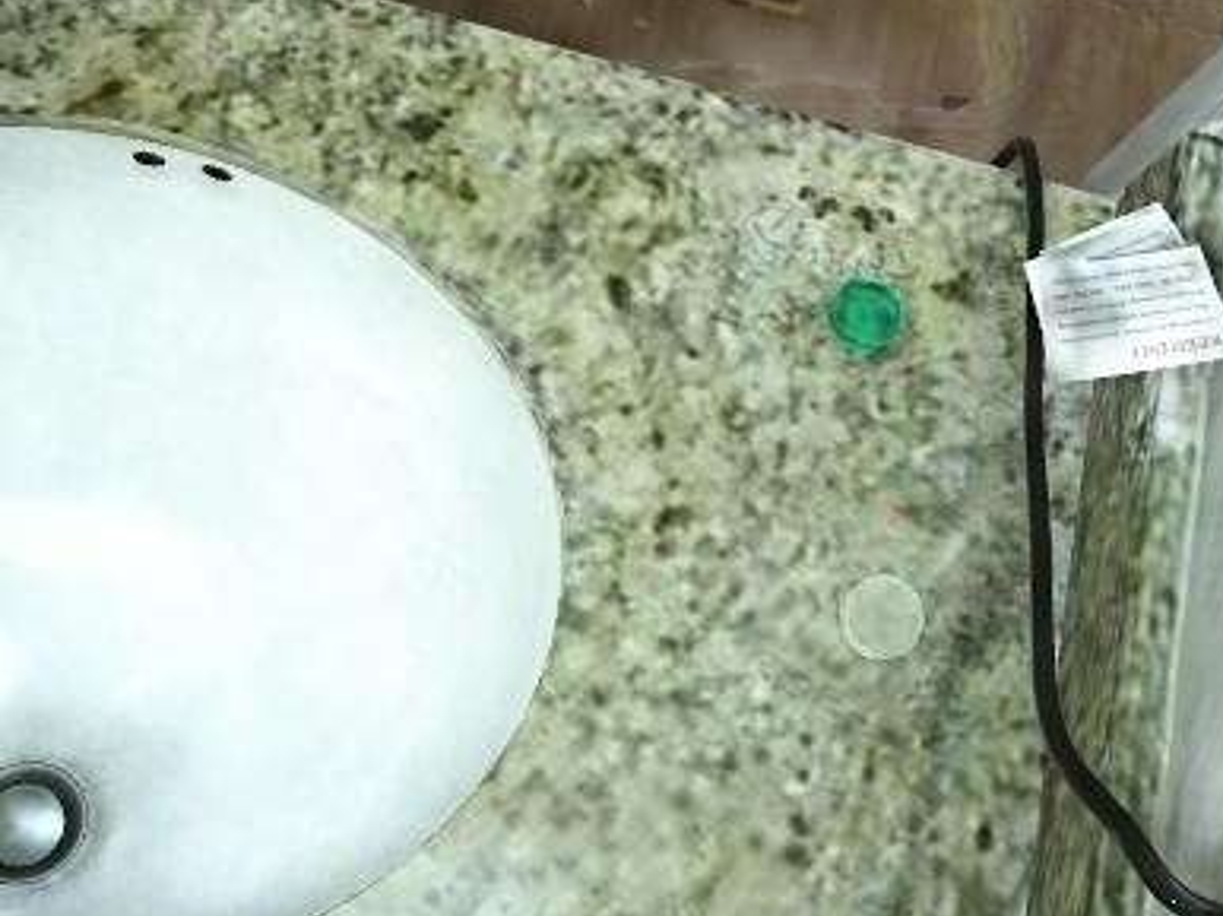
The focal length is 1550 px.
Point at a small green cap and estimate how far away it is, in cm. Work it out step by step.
Pixel: (866, 315)
Opposite edges: (848, 282), (880, 346)
Span in pixels = √((880 - 848)² + (346 - 282)²) = 72 px
Actual span ≈ 3.4 cm
Depth = focal length × actual span / span in pixels = 1550 × 3.4 / 72 = 73.2 cm
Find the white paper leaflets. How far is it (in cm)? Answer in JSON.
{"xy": [1085, 305], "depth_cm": 63.9}
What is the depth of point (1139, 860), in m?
0.461
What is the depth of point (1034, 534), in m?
0.568
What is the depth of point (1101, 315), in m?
0.639
